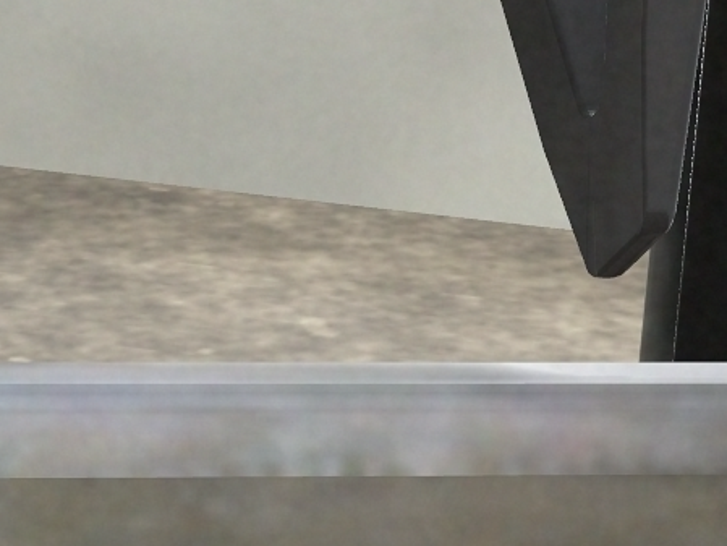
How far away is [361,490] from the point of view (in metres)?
0.475

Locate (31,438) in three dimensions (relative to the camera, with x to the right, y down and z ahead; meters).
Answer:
(-0.041, 0.020, 0.465)

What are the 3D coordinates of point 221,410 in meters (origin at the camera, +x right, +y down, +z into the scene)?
(-0.018, 0.017, 0.469)

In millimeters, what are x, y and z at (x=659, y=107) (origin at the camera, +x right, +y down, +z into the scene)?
(27, -15, 351)

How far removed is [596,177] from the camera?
36.1 cm

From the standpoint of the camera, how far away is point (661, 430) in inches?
18.91

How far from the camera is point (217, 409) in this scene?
46.9 cm

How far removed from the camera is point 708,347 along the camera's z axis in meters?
0.845

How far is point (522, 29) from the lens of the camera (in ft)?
1.248

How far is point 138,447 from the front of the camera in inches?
18.44

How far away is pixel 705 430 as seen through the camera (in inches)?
18.95

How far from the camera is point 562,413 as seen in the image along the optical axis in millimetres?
477
